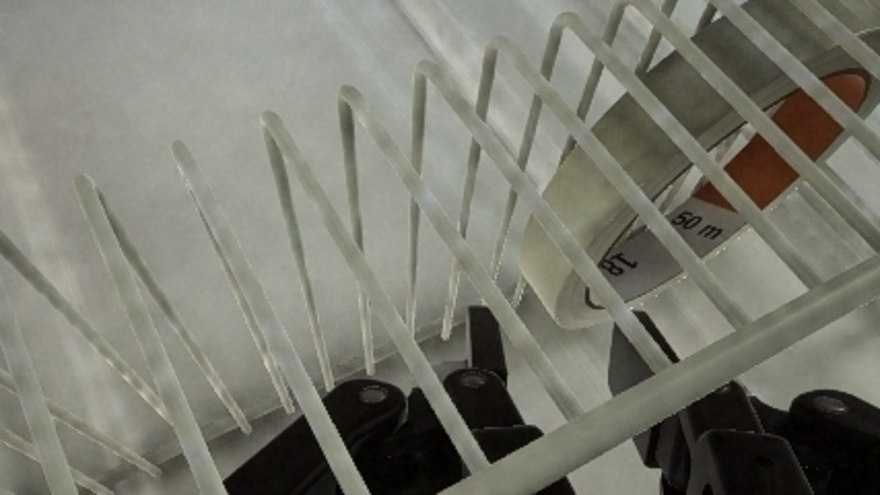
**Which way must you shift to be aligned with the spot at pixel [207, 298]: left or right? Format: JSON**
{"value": "left"}

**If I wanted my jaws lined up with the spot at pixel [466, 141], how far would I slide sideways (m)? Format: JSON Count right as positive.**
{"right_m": -0.018}

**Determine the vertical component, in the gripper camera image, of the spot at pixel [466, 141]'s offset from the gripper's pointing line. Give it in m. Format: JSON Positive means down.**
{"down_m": -0.030}

